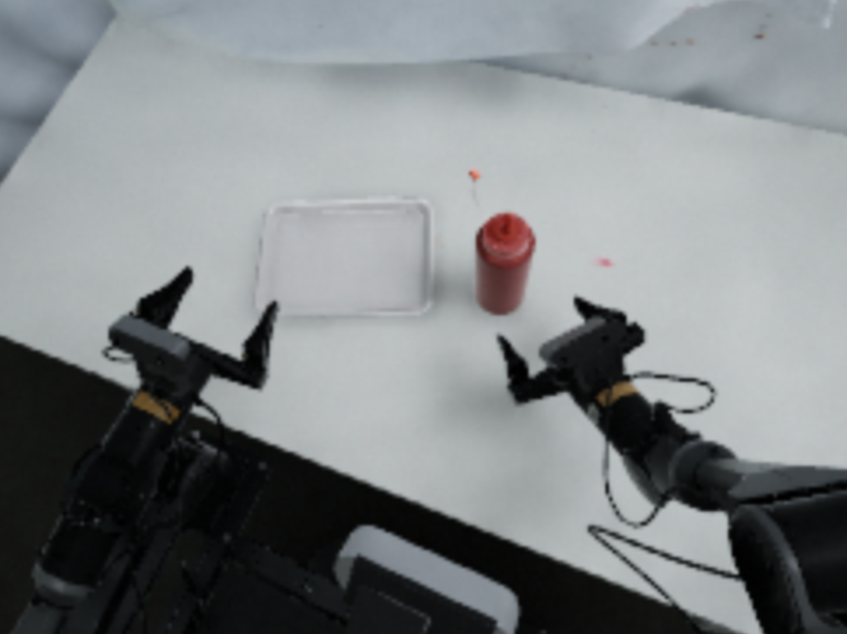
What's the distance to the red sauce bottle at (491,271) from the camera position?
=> Depth: 76.7 centimeters.
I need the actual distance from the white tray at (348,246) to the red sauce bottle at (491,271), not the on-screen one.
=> roughly 26.3 centimeters
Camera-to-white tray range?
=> Maybe 95.8 centimeters.
